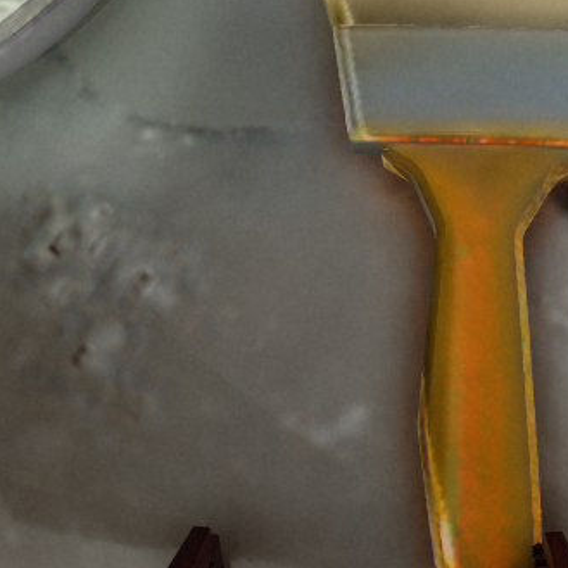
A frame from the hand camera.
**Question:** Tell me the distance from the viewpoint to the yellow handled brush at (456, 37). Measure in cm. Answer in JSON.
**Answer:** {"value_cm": 14.7}

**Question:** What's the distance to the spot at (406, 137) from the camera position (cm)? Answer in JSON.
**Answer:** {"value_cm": 14.6}

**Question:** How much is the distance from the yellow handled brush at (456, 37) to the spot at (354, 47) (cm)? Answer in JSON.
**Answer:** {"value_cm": 2.5}

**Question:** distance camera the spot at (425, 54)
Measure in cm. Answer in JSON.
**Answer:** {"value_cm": 14.8}

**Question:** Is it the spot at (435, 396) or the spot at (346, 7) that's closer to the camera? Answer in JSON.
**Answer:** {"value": "spot at (435, 396)"}

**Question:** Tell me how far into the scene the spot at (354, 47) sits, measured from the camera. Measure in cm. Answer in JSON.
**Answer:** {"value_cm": 15.2}

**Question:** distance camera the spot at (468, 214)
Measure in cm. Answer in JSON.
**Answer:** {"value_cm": 14.0}

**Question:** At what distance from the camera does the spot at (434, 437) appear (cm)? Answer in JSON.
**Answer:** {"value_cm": 13.2}

